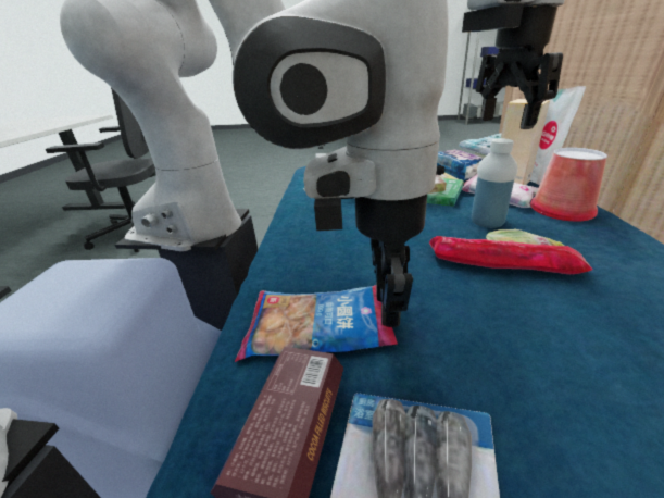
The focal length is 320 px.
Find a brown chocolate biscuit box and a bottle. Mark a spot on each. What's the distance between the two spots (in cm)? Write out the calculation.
Brown chocolate biscuit box: at (296, 387), depth ≈ 29.7 cm
Bottle: at (500, 185), depth ≈ 57.7 cm
Offset in the image plane ≈ 40.0 cm
Depth offset = 57.7 - 29.7 = 28.0 cm
Total distance = √(offset in the image plane² + depth offset²) = √(40.0² + 28.0²) = 48.8 cm
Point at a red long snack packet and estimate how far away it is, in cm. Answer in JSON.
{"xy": [556, 258], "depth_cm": 47.1}
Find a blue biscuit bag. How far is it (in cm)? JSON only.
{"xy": [334, 323], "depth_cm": 39.6}
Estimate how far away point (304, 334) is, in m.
0.383
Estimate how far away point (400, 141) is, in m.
0.269
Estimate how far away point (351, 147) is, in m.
0.295
